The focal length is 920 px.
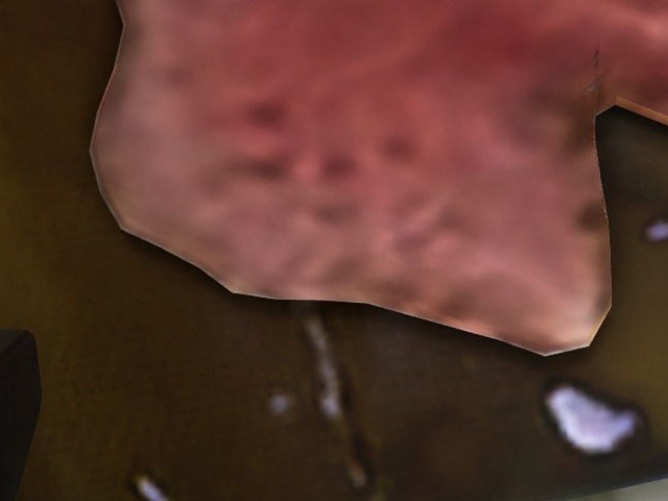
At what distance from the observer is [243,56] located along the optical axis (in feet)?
0.480

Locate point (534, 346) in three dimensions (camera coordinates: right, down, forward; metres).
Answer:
(0.032, 0.015, 0.147)

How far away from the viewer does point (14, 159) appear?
0.159 metres

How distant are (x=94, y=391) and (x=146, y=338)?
0.014 metres

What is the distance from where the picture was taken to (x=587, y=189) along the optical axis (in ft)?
0.465

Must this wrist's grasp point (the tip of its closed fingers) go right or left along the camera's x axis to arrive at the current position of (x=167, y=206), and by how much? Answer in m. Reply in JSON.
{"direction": "left", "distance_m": 0.034}

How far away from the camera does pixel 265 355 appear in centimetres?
15.7

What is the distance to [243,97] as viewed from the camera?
0.482ft

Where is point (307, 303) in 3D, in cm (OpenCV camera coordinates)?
(-0.4, 0.9, 15.5)

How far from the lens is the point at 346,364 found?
15.5 centimetres

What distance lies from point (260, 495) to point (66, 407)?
3.7 centimetres

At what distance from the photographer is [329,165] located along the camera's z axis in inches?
5.75

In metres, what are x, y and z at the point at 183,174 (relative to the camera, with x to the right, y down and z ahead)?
(-0.024, -0.012, 0.149)

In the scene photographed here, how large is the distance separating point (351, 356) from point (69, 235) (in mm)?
53

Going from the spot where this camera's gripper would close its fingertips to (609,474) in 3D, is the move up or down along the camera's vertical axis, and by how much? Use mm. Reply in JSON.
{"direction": "down", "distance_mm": 22}

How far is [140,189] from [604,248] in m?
0.074

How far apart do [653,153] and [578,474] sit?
53 mm

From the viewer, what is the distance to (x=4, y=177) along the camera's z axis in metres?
0.159

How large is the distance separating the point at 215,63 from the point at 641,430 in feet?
0.296

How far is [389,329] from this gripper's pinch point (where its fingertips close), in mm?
41

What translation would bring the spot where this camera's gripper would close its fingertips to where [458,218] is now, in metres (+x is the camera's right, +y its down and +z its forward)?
(0.012, -0.020, 0.032)

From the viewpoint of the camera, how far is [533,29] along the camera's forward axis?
5.53 inches
